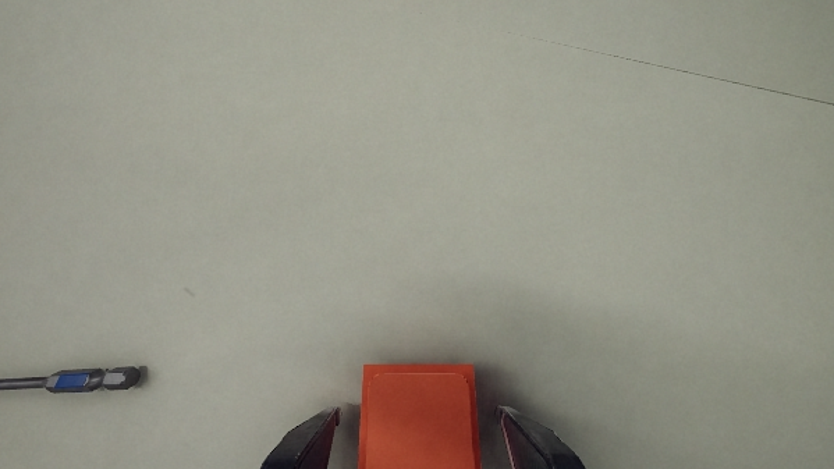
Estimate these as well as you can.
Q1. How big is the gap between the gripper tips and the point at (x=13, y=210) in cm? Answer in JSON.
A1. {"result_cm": 19.1}

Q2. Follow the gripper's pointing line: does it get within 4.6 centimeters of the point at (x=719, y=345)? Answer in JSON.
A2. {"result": false}

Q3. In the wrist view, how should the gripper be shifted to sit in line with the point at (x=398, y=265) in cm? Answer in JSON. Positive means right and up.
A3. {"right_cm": -0.7, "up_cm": 3.8}

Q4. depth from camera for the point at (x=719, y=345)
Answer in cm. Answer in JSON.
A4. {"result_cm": 10.5}

